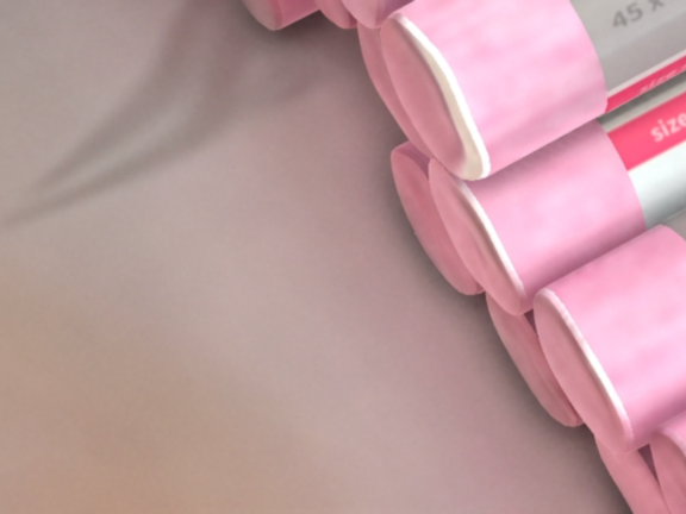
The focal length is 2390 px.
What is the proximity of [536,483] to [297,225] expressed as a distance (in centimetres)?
6.1

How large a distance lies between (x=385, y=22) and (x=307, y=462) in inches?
3.21

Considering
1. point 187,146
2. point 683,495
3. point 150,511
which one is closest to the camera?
point 683,495

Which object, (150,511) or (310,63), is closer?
(150,511)

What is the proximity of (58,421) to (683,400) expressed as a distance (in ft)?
0.357

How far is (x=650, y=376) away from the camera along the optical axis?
13.63 inches

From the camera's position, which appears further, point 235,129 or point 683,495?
point 235,129

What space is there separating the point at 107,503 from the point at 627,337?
3.80 inches

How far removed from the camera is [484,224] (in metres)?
0.355

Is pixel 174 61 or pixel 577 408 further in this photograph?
pixel 174 61

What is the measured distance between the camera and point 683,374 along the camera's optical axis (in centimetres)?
34.8

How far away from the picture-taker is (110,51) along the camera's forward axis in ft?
1.395

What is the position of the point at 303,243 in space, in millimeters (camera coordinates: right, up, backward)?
(-7, 2, -409)

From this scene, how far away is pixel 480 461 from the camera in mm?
393

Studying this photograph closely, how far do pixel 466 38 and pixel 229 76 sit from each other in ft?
0.298

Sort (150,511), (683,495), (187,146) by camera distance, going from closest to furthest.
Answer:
(683,495) < (150,511) < (187,146)

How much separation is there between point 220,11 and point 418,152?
0.195 feet

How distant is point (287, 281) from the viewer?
1.334 feet

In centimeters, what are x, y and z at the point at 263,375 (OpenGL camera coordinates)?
(-1.3, -2.0, -40.0)

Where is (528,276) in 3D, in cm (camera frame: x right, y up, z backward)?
(2.8, -0.3, -35.8)

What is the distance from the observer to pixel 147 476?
394 mm

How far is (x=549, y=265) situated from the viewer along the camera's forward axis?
1.178 ft

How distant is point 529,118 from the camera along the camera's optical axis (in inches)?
13.50
